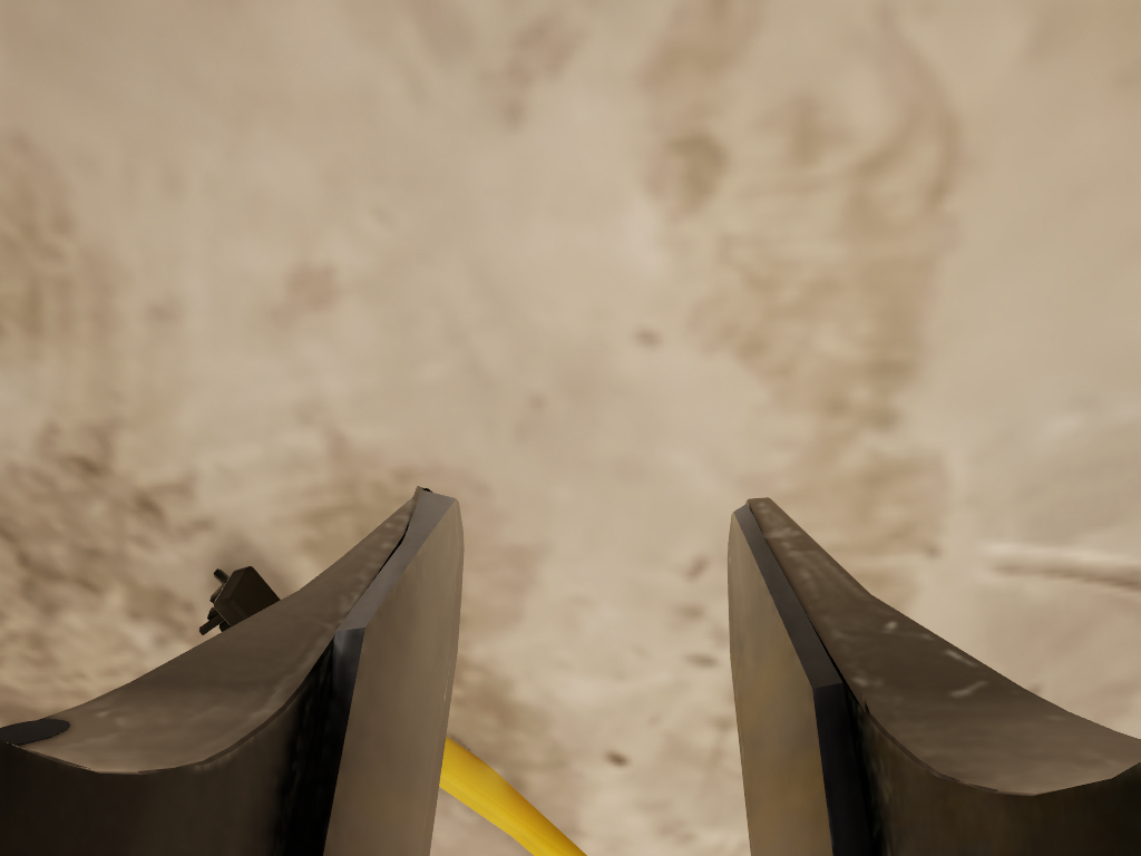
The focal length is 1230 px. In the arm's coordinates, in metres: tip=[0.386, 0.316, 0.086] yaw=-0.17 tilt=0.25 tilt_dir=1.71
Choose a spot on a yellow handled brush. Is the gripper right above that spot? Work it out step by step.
Yellow handled brush: at (494, 790)
Spot straight below the gripper: (620, 267)
Error right in the picture ~ -0.025 m
Error up in the picture ~ -0.128 m
Picture right, in the arm's axes = (cos(yaw), sin(yaw)) = (cos(-0.17), sin(-0.17)) = (0.986, -0.169)
Picture up, in the arm's axes = (-sin(yaw), cos(yaw)) = (0.169, 0.986)
Move = error right * picture right + error up * picture up = -0.025 * (0.986, -0.169) + (-0.128) * (0.169, 0.986) = (-0.046, -0.122) m
Target = tip + move = (0.386, 0.316) + (-0.046, -0.122) = (0.340, 0.194) m
Length of the move = sqrt((-0.046)**2 + (-0.122)**2) = 0.130 m
Lined up (within 0.02 m)? 0.130 >= 0.02, so no
